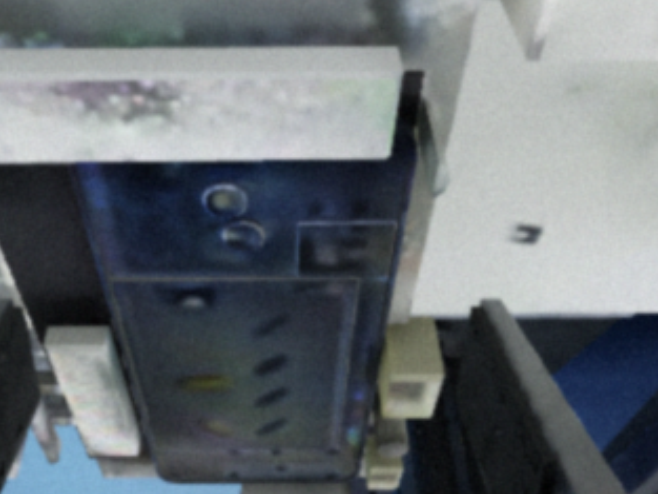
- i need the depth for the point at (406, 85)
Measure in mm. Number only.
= 149
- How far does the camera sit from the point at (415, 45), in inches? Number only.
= 5.7
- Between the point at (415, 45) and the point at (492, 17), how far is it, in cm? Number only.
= 10.8
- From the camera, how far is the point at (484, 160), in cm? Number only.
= 28.3
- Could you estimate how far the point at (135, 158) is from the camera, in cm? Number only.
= 13.6
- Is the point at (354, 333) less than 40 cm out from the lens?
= Yes
